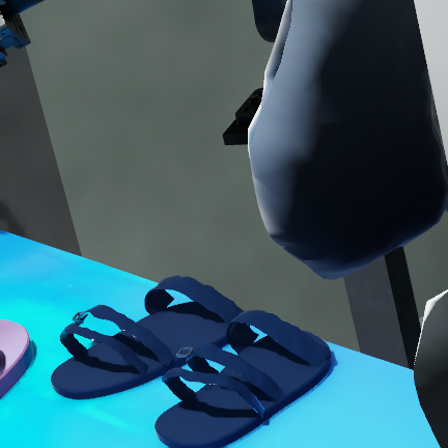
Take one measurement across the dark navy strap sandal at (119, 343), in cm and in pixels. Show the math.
Real size ≈ 16.7 cm
Endpoints: (53, 370), (231, 300)
Apparent size = √((231 − 53)² + (370 − 300)²) = 191 px
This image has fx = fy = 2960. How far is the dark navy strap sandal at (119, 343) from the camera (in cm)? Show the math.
Distance from the camera = focal length × real size ÷ apparent size = 2960 × 16.7 ÷ 191 = 258.8 cm
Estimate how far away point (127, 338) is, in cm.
262.3
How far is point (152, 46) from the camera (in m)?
3.869
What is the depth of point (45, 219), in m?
3.828
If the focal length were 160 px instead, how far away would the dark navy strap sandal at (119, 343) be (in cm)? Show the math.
Distance from the camera = focal length × real size ÷ apparent size = 160 × 16.7 ÷ 191 = 14.0 cm
